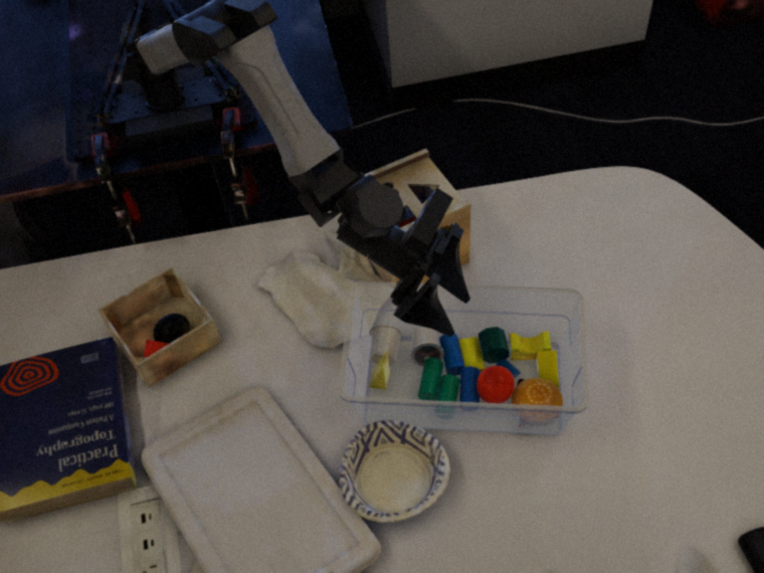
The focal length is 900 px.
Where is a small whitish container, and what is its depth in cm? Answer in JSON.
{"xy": [388, 334], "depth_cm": 135.2}
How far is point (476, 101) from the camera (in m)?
2.82
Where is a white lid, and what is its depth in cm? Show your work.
Position in the image: (257, 464)
Endpoints: (189, 546), (324, 467)
Apparent size = √((324 − 189)² + (546 − 467)²) = 156 px
Actual size ≈ 20.6 cm
Distance = focal length × actual size ÷ apparent size = 900 × 20.6 ÷ 156 = 118.8 cm
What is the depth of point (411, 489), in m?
1.25
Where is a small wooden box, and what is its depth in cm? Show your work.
Position in the image: (149, 300)
Endpoints: (137, 286), (186, 365)
Apparent size = √((186 − 137)² + (365 − 286)²) = 93 px
Actual size ≈ 14.7 cm
Distance = focal length × actual size ÷ apparent size = 900 × 14.7 ÷ 93 = 142.3 cm
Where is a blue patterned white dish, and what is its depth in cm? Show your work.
Position in the image: (407, 470)
Endpoints: (343, 456), (444, 490)
Apparent size = √((444 − 343)² + (490 − 456)²) = 107 px
Actual size ≈ 14.8 cm
Distance = focal length × actual size ÷ apparent size = 900 × 14.8 ÷ 107 = 124.5 cm
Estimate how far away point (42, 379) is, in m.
1.34
